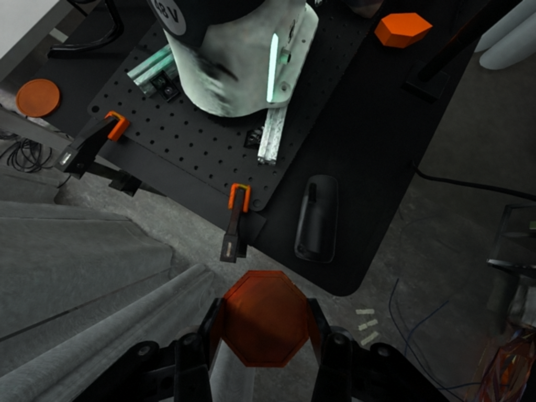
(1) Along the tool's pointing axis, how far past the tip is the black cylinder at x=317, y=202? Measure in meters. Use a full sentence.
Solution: The axial distance from the jaws to the black cylinder at x=317, y=202 is 0.097 m.
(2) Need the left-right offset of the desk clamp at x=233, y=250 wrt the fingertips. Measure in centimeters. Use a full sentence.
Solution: Taken left-right from the claw, the desk clamp at x=233, y=250 is located 3.9 cm to the left.
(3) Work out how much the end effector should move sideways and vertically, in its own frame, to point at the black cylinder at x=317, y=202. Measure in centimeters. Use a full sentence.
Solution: The sideways and vertical offset from the gripper's axis to the black cylinder at x=317, y=202 is 6.6 cm to the right and 7.6 cm up.
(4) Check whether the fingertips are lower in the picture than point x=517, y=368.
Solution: No.
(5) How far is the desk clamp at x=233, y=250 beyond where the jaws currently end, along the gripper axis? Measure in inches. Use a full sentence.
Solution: Along where the gripper points, the separation between its tips and the desk clamp at x=233, y=250 is 3.2 in.
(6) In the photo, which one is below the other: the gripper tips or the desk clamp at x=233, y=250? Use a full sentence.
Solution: The gripper tips appear below the desk clamp at x=233, y=250 in the photo.
